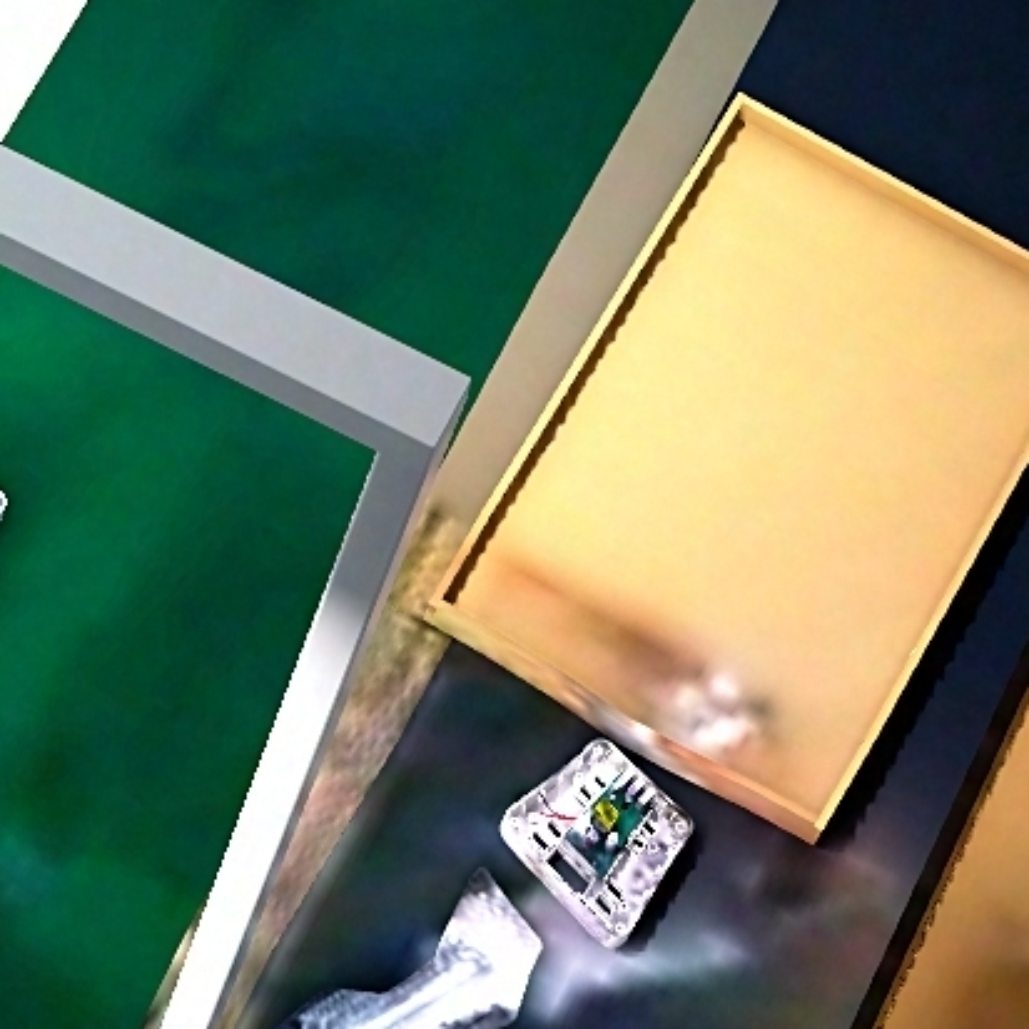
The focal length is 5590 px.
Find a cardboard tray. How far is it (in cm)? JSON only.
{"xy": [721, 407], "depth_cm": 381.3}
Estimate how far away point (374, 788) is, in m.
3.649
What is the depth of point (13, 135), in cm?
386.4
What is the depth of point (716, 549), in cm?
375.8
